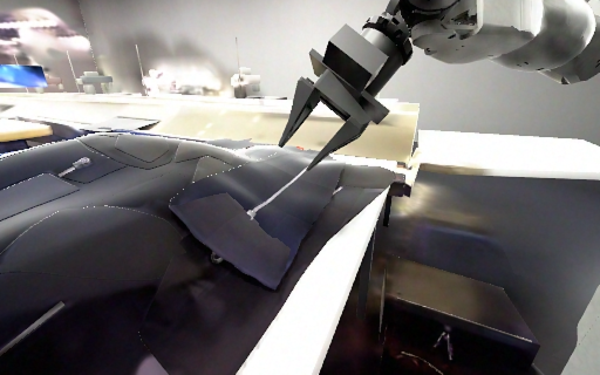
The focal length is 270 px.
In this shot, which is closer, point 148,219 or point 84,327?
point 84,327

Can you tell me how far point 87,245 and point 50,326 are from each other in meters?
0.060

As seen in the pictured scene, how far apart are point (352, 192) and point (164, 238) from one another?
1.098 ft

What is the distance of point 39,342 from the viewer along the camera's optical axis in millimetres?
170

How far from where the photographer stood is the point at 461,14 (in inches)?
12.22

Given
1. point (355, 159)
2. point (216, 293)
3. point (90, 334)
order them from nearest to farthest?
point (90, 334) < point (216, 293) < point (355, 159)

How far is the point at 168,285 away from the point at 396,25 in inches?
12.53

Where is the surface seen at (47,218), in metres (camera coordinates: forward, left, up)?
(0.221, 0.211, -0.026)

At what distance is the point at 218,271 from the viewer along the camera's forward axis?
26.5 cm

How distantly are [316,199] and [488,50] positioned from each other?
301 mm

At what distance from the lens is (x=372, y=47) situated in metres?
0.203

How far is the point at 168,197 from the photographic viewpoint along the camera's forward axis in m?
0.293

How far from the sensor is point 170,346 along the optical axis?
20.4 centimetres

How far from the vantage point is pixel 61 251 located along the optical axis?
0.204m

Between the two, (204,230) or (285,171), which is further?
(285,171)

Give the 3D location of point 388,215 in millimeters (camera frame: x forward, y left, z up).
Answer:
(2033, -677, -211)

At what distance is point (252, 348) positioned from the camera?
20.9 centimetres
